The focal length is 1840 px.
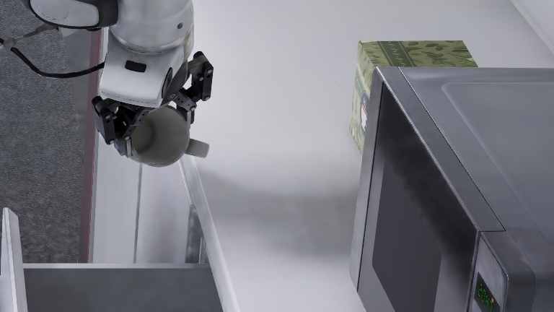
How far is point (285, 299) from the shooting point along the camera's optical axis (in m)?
1.91

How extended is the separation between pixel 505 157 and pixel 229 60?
2.939 feet

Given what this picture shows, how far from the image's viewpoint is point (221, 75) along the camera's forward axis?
2.45 metres

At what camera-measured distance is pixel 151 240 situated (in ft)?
8.45

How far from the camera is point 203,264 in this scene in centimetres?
222.6

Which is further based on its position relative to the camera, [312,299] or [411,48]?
[411,48]

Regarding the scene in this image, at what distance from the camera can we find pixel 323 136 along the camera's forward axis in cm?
229.6

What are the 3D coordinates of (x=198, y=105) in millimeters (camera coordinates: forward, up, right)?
(2348, 64, -100)

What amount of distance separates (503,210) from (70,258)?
2.36m

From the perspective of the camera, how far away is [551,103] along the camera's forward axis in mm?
1780

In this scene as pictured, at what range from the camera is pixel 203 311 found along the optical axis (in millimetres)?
2243

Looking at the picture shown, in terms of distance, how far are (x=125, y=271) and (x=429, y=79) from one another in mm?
555

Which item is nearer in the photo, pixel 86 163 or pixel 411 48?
pixel 411 48

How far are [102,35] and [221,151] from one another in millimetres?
1080

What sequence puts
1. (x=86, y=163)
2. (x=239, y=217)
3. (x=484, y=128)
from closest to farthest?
1. (x=484, y=128)
2. (x=239, y=217)
3. (x=86, y=163)

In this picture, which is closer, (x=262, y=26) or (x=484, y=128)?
(x=484, y=128)

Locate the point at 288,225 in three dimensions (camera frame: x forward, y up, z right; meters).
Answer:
(2.064, -0.078, 0.013)

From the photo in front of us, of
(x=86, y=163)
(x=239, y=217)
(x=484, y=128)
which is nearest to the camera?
(x=484, y=128)

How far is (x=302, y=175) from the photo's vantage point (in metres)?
2.19

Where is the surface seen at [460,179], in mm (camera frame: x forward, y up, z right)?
(1606, -20, 160)

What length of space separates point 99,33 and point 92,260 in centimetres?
44.4

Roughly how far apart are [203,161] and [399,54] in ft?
0.89

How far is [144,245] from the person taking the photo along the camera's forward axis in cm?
265.7
